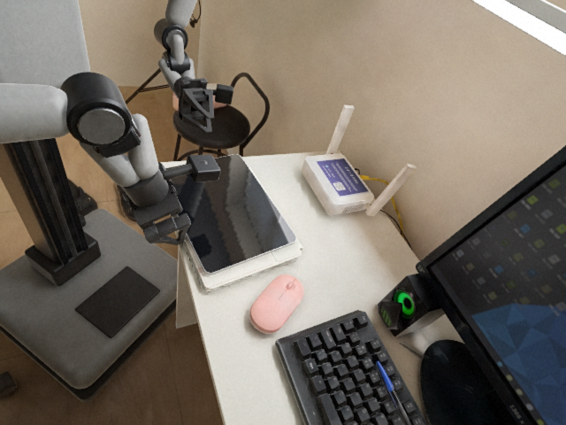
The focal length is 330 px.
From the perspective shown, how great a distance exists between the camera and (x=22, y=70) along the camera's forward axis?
50.3 centimetres

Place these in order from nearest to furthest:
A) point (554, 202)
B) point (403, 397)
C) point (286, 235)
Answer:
point (554, 202) < point (403, 397) < point (286, 235)

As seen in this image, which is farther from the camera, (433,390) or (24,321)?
(24,321)

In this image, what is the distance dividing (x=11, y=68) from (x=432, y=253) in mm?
684

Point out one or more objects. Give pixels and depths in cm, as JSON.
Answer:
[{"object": "black stool", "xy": [233, 120], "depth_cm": 131.2}, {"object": "pink mouse", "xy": [261, 312], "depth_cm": 50.6}, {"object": "pen", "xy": [386, 382], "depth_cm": 45.2}, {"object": "white router", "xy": [343, 182], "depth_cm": 72.6}, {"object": "black speaker", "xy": [406, 297], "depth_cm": 53.4}]

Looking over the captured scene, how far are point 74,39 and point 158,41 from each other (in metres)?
0.278

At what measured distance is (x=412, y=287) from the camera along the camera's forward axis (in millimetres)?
507

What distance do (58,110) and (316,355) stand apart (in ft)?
1.418

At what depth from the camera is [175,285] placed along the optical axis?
1.146 m

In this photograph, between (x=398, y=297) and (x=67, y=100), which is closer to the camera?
(x=67, y=100)

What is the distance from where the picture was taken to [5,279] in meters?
1.015

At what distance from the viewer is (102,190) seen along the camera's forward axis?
155.9cm

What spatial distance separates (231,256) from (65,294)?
2.535 feet

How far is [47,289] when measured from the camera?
102.7cm

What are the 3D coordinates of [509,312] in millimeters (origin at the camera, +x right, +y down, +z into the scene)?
(289, 128, 424)

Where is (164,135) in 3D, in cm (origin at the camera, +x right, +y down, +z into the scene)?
(-68.2, -44.7, 192.4)

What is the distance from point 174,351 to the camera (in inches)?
46.65

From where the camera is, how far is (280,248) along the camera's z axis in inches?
23.48
